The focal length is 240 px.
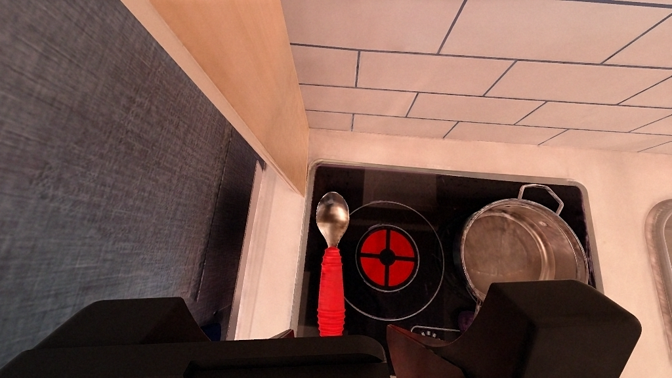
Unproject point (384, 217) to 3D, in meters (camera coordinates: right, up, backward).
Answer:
(0.047, -0.028, -0.234)

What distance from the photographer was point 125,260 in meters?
0.188

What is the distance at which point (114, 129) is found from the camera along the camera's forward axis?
6.71 inches

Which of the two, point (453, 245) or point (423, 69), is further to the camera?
point (453, 245)

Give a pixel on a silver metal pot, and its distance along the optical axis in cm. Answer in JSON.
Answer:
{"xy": [506, 246], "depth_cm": 22.4}

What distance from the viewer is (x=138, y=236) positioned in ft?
0.651

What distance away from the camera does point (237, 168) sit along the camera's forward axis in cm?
36.6

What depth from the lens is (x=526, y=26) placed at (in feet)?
0.420

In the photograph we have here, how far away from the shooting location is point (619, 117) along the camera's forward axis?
195 millimetres

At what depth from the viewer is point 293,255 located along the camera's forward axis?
231mm

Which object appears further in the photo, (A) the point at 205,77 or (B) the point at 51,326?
(B) the point at 51,326

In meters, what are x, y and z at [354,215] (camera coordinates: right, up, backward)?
(0.018, -0.026, -0.235)

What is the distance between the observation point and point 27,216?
0.128 metres

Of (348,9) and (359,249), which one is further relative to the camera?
(359,249)

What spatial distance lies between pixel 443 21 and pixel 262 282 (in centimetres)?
24.1

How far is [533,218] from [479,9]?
0.188 meters

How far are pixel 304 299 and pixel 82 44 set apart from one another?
0.784 ft

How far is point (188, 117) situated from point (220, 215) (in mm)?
138
